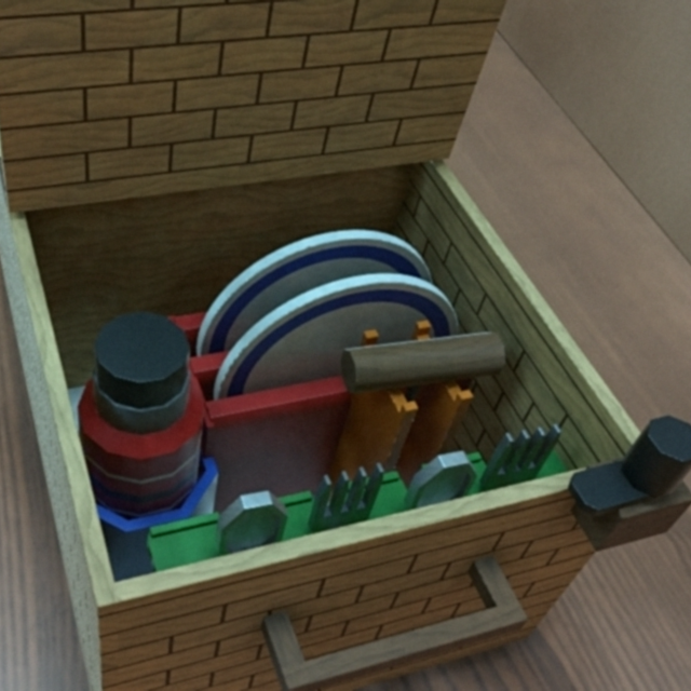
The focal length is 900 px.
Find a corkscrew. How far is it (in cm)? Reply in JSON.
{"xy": [442, 353], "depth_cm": 33.3}
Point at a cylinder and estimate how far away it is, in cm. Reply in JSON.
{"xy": [141, 371], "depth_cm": 30.5}
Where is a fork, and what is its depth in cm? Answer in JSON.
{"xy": [356, 513], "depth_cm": 30.7}
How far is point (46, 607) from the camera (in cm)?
38.4
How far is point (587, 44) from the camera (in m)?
0.656
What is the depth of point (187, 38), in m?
0.304
